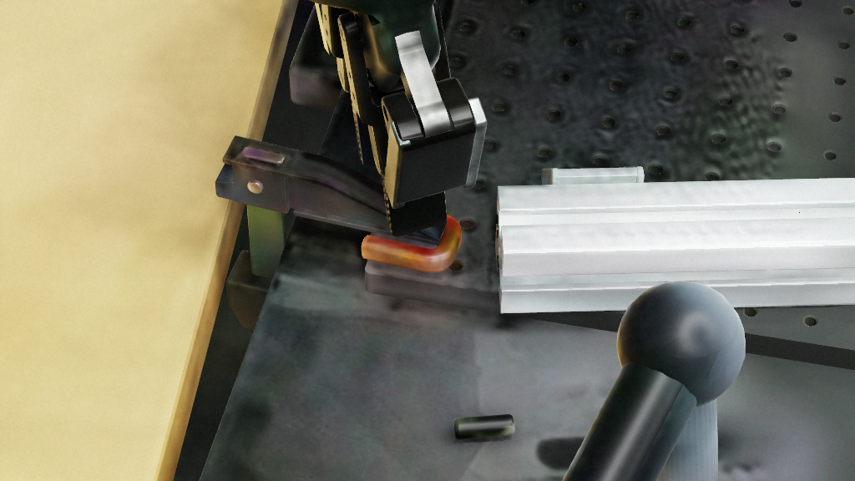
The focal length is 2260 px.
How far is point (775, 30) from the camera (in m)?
1.081
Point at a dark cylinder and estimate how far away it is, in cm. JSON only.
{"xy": [478, 427], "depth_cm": 91.9}
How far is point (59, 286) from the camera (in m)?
1.002
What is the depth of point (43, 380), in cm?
96.4
